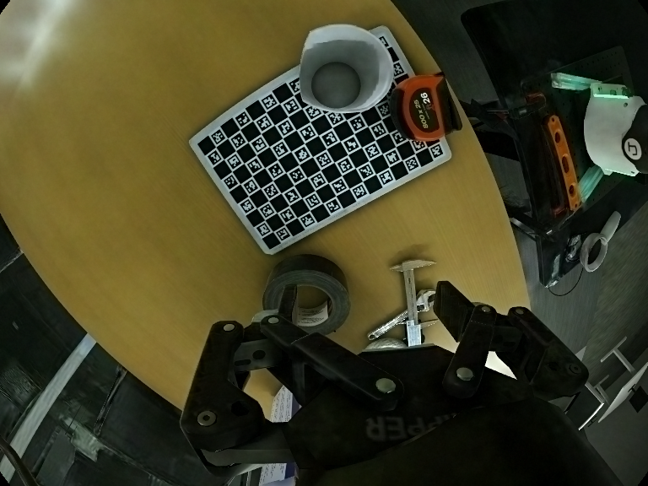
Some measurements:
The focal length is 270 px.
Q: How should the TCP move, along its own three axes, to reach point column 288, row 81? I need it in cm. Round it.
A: Left: 6 cm, up: 18 cm, forward: 18 cm
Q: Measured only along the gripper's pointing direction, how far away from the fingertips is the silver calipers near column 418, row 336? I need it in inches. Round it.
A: Approximately 9 in
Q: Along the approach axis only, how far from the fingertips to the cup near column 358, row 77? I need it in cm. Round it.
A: Approximately 17 cm
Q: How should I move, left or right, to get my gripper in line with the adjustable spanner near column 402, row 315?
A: Right
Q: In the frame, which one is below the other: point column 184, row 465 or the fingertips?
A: Point column 184, row 465
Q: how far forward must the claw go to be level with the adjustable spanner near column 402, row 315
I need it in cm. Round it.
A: Approximately 23 cm
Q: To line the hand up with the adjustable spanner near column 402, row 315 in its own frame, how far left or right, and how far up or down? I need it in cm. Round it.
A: Right: 12 cm, down: 17 cm
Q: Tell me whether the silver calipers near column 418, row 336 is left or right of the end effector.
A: Right
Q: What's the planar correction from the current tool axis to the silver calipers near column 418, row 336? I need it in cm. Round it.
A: Right: 15 cm, down: 22 cm
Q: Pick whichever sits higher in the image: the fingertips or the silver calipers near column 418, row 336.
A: The fingertips
